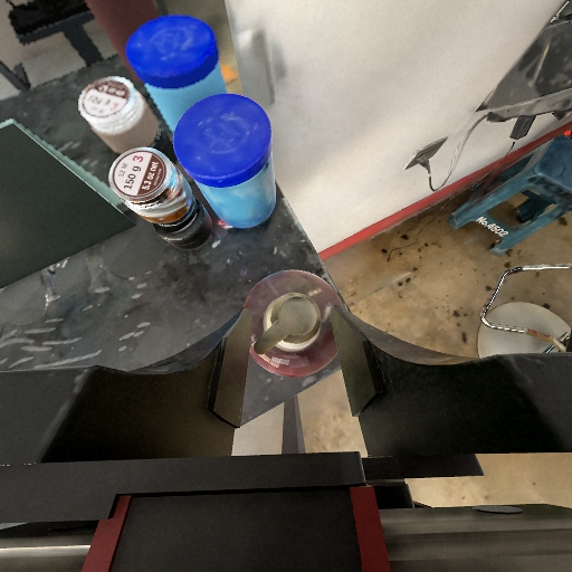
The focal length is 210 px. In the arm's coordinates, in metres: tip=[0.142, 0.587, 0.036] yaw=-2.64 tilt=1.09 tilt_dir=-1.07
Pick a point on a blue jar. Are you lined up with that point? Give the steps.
Blue jar: at (261, 194)
Where the gripper would land if lowered straight down: (289, 309)
Error right in the image ≈ -0.030 m
Error up in the image ≈ 0.162 m
Image right, in the arm's axes = (cos(yaw), sin(yaw)) = (cos(-2.64), sin(-2.64)) = (-0.877, -0.481)
Image up, in the arm's axes = (-sin(yaw), cos(yaw)) = (0.481, -0.877)
Move = error right × image right + error up × image up = -0.030 × (-0.877, -0.481) + 0.162 × (0.481, -0.877) = (0.104, -0.128) m
Target = tip + move = (0.142, 0.587) + (0.104, -0.128) = (0.246, 0.459) m
Length of the move = √(0.104² + (-0.128)²) = 0.165 m
Lined up (within 0.02 m)? 0.165 ≥ 0.02, so no
